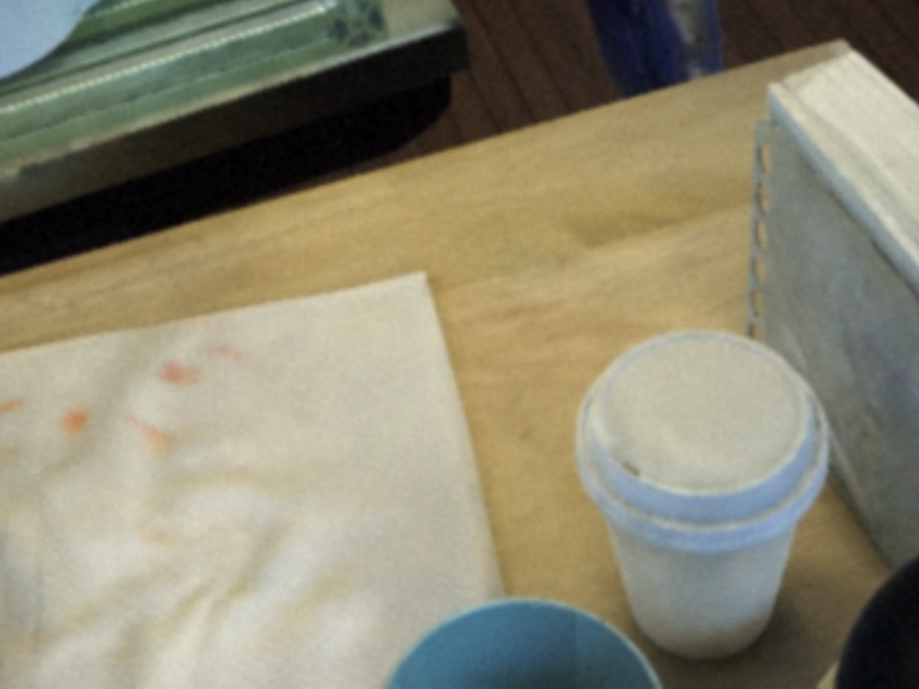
<question>For my lab report, what is the width of the white lidded cup at (704,471)?
a. 9 centimeters b. 19 centimeters c. 4 centimeters d. 42 centimeters</question>
<answer>a.</answer>
<question>Say the depth of the white lidded cup at (704,471).
a. 51 centimeters b. 230 centimeters c. 108 centimeters d. 24 centimeters</question>
<answer>a.</answer>
<question>What's the distance from my viewpoint to the napkin holder at (823,283)?
a. 501 centimeters b. 244 centimeters c. 119 centimeters d. 58 centimeters</question>
<answer>d.</answer>
<question>From where this photo was taken, how far away is the white paper napkins at (878,136)?
a. 53 centimeters b. 212 centimeters c. 106 centimeters d. 424 centimeters</question>
<answer>a.</answer>
